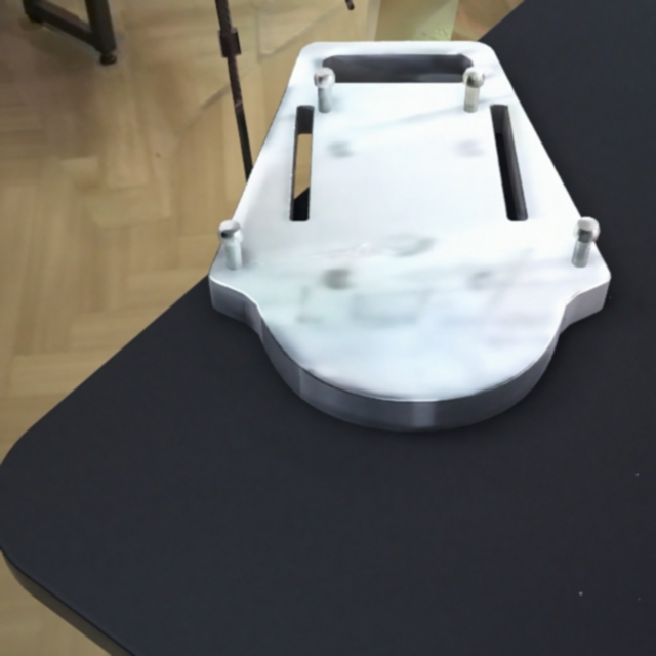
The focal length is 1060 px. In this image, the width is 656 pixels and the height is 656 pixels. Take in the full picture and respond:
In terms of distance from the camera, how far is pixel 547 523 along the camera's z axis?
0.43 meters

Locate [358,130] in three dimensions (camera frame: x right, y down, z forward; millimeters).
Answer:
(16, -107, 575)

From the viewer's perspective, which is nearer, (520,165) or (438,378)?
(438,378)

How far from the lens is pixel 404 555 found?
0.42 meters

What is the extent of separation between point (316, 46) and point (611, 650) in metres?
0.39

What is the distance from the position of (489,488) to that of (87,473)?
16.8cm

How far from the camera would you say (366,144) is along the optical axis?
1.859ft

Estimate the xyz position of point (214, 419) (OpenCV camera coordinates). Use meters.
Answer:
(-0.050, 0.040, 0.465)

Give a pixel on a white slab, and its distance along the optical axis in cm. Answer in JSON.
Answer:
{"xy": [475, 304], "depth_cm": 48.2}

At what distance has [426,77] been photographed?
63.8 centimetres

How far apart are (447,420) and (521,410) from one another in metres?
0.04

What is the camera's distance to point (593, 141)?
0.60 m

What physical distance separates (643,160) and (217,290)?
0.26 meters

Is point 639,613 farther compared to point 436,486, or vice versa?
point 436,486

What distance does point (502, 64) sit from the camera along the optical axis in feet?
2.15

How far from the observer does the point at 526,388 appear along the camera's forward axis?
467mm

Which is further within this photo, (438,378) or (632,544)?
(438,378)

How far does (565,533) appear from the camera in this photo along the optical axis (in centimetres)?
42.3
